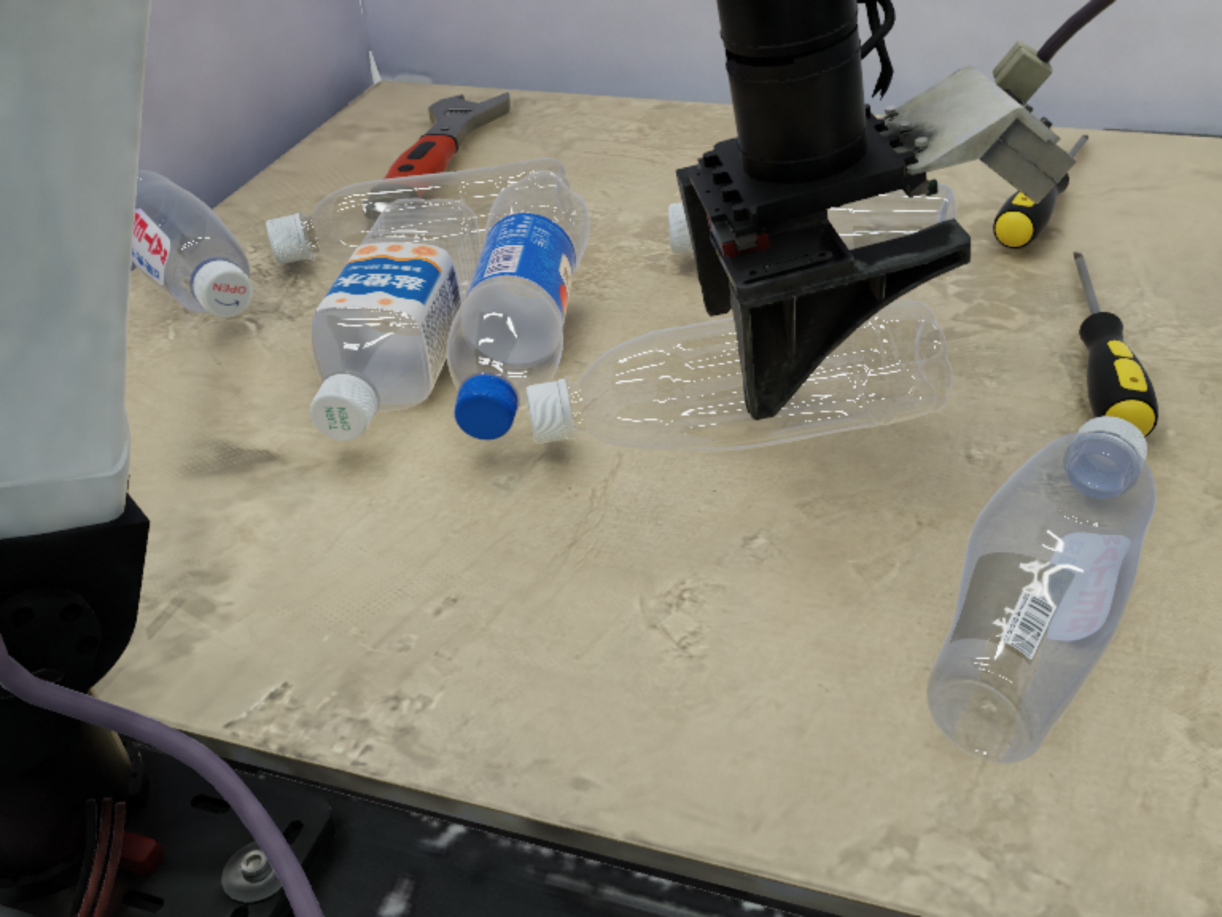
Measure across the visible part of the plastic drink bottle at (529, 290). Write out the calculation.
True size ≈ 5.5 cm
Opposite edges: (474, 274), (567, 302)
Size in the image = √((567 − 474)² + (302 − 274)²) = 97 px
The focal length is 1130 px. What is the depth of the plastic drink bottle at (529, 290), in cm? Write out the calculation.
Depth = focal length × true size ÷ size in the image = 1130 × 5.5 ÷ 97 = 64.1 cm
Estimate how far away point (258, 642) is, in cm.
49.5
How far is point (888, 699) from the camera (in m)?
0.453
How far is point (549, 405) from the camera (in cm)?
55.9
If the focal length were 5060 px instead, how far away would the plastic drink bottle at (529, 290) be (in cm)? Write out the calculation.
Depth = focal length × true size ÷ size in the image = 5060 × 5.5 ÷ 97 = 286.9 cm
